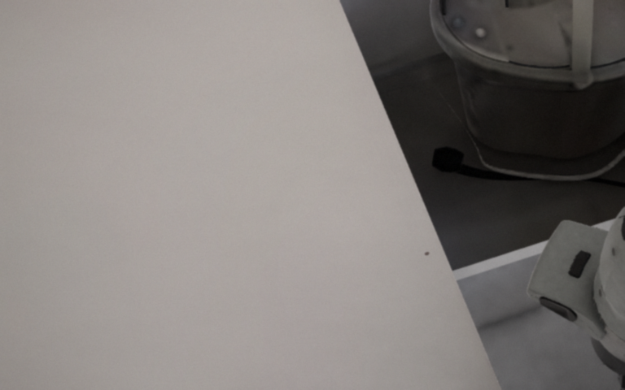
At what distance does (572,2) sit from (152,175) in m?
0.769

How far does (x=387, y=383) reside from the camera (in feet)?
4.347

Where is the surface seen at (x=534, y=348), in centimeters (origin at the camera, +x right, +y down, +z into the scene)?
(21.1, 14.6, 153.2)

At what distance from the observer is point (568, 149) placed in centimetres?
219.3

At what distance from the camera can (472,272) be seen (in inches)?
56.51

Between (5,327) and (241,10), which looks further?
(241,10)

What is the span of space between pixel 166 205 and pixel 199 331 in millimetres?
126

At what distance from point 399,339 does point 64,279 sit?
294 millimetres

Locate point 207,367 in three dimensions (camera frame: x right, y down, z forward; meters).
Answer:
(-0.087, 0.144, 1.341)

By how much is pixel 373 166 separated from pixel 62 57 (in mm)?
314

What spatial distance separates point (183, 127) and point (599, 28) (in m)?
0.722

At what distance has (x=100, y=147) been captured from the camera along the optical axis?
144.8 centimetres

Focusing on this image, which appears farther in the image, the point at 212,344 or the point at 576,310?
the point at 212,344

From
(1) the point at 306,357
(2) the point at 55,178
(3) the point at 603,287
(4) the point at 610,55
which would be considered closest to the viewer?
(3) the point at 603,287

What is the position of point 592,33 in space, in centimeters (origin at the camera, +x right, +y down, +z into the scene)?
(33.5, -19.4, 193.1)

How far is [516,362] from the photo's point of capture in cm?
152.6

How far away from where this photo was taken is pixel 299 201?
1.410m

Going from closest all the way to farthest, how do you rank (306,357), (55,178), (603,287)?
(603,287), (306,357), (55,178)

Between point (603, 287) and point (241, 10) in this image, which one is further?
point (241, 10)

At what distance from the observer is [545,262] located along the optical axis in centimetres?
118.0

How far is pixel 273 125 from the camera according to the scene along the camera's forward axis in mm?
1448

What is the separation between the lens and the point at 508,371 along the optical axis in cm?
152.2

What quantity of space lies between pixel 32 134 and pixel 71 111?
4.0cm
